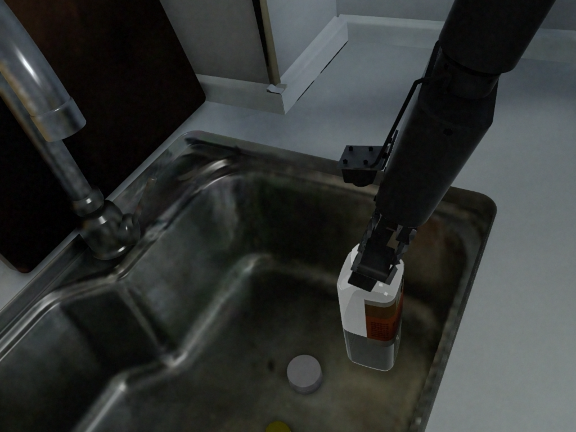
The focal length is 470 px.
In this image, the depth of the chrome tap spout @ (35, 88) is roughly 10 in.
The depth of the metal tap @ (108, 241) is 19 in.
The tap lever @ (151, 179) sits 19 in from the camera.
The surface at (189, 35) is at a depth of 24 in.
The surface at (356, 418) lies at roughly 21 in from the camera.
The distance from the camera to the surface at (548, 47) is 23 in.
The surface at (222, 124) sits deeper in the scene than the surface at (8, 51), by 15 in.
